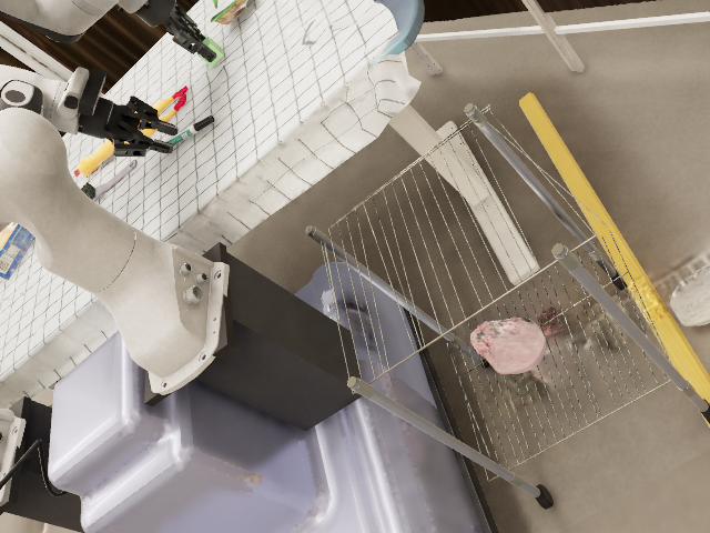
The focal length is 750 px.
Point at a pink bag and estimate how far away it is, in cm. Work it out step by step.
Pixel: (495, 343)
Edge pixels: (472, 345), (545, 345)
Apparent size = 545 - 472 = 73 px
Real size ~ 14.5 cm
Distance = focal length * real size / apparent size = 750 * 14.5 / 73 = 149.0 cm
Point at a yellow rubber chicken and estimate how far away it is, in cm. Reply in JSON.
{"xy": [93, 161], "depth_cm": 161.9}
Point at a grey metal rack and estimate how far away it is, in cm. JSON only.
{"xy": [578, 271], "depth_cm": 94.0}
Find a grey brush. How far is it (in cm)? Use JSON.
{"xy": [88, 189], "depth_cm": 155.2}
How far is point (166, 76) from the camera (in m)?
1.646
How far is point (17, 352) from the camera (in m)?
1.464
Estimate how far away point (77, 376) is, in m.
1.205
